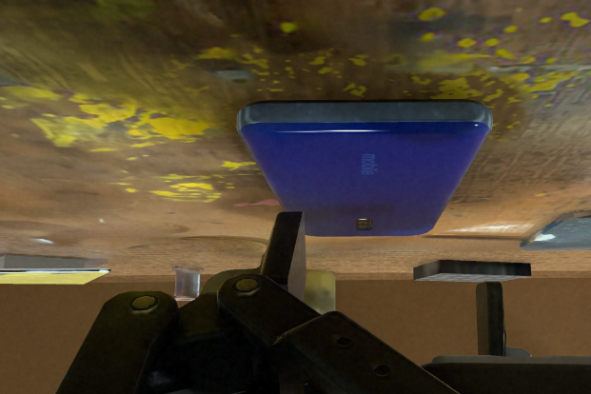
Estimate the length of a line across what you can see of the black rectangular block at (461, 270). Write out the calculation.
Actual size ≈ 10.6 cm
Opposite edges: (413, 270), (530, 270)
Size in the image = 530 − 413 = 117 px
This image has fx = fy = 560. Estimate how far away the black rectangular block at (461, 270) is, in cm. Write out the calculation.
Distance from the camera = focal length × actual size / size in the image = 560 × 10.6 / 117 = 50.7 cm
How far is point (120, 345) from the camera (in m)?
0.094
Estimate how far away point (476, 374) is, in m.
0.091
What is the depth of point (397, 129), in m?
0.169
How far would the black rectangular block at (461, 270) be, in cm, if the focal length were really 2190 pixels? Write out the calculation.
Distance from the camera = focal length × actual size / size in the image = 2190 × 10.6 / 117 = 198.4 cm
